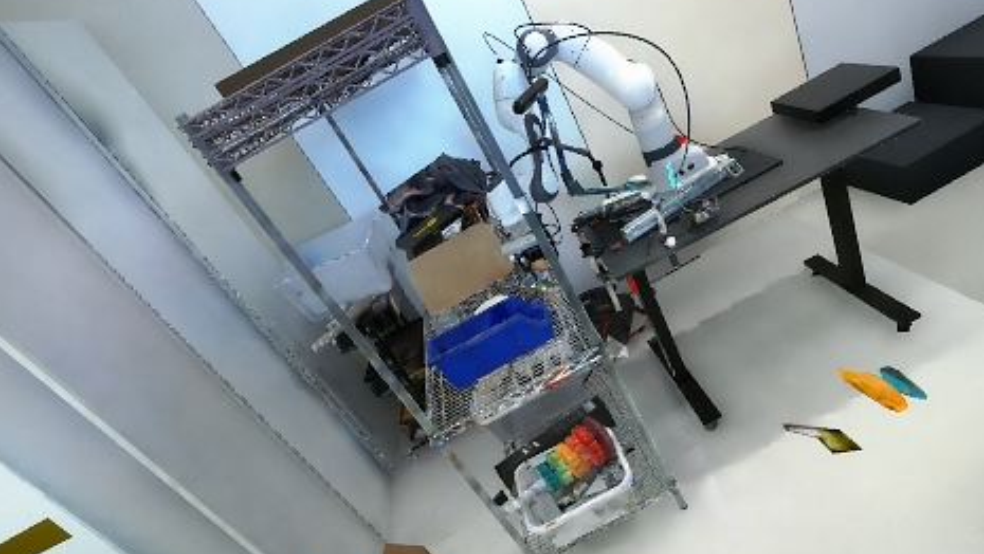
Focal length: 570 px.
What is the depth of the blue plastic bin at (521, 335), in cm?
168.7
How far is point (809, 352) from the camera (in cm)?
216.5
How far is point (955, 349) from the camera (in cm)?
188.1
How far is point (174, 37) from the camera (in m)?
2.18
